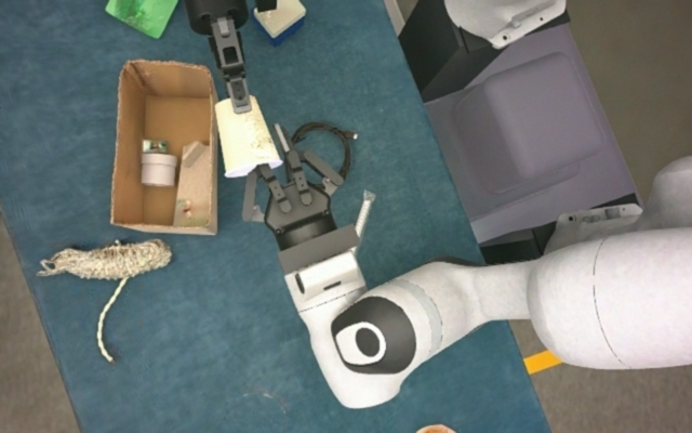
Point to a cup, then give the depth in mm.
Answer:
(240, 152), 777 mm

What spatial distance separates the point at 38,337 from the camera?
1756mm

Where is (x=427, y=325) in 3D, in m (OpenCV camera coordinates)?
(0.085, 0.114, 0.696)

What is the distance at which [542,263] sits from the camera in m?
0.574

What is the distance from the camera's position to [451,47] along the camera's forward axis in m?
1.213

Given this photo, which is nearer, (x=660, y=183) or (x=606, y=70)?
(x=660, y=183)

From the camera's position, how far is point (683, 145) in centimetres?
204.2

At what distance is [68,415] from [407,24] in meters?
1.309

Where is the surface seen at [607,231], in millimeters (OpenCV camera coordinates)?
(399, 22, 1016)

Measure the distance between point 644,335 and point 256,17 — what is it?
79.1cm

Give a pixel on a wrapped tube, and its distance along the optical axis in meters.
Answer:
[361, 224], 1.108 meters

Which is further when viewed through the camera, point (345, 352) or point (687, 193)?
point (687, 193)

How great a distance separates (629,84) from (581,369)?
0.875 m

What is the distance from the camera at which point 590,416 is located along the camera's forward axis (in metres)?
1.923

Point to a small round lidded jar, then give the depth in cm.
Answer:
(149, 170), 103.2 cm

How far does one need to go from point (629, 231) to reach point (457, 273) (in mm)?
309

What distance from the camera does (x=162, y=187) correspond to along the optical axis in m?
1.081

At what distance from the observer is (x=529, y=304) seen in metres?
0.577

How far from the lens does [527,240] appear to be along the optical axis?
1.170 m

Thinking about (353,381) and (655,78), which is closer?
(353,381)
